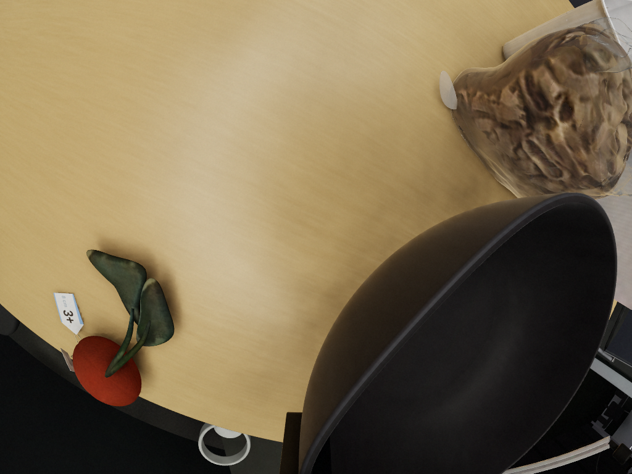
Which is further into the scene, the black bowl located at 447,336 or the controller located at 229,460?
The controller.
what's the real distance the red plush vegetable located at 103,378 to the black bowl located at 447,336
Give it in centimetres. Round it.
Around 29 cm.
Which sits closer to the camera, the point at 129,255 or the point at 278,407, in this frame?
The point at 129,255.
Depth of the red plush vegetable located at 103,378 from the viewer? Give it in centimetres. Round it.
Around 18 cm.
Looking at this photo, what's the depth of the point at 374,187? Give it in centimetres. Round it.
Around 24 cm.
